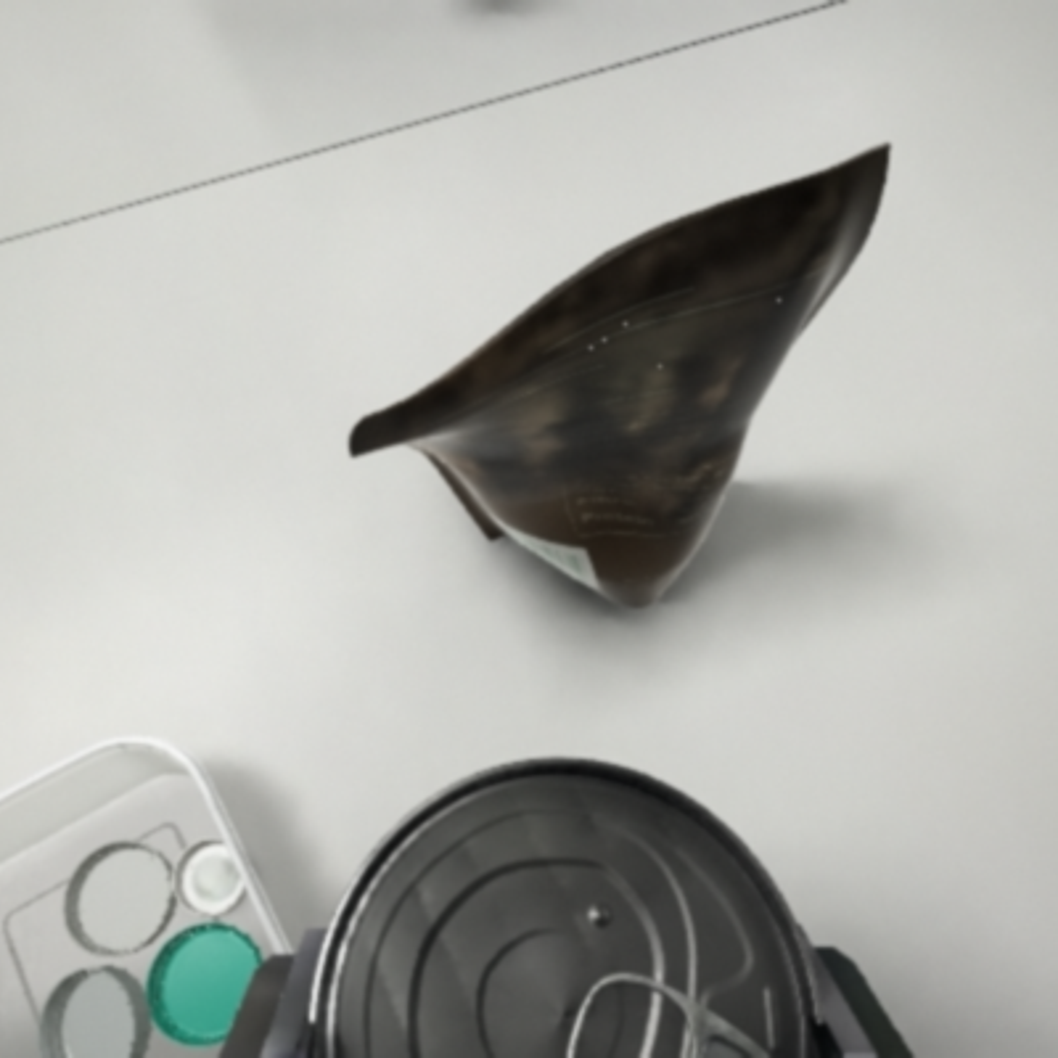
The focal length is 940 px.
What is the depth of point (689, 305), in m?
0.251
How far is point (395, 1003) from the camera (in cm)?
14.1
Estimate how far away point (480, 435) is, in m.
0.285
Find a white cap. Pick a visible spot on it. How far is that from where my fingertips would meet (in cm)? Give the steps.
Where the fingertips would meet: pixel (551, 948), depth ≈ 17.4 cm
White cap: pixel (104, 913), depth ≈ 35.4 cm
Ahead = object depth − fingertip depth = 35.4 − 17.4 = 18.0 cm
Right of the fingertips ≈ -15.8 cm
Down from the fingertips ≈ 6.7 cm
Distance = √(ahead² + right² + down²) = √(18.0² + (-15.8)² + 6.7²) = 24.9 cm
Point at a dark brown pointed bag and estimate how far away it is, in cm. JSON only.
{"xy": [694, 324], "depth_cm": 25.7}
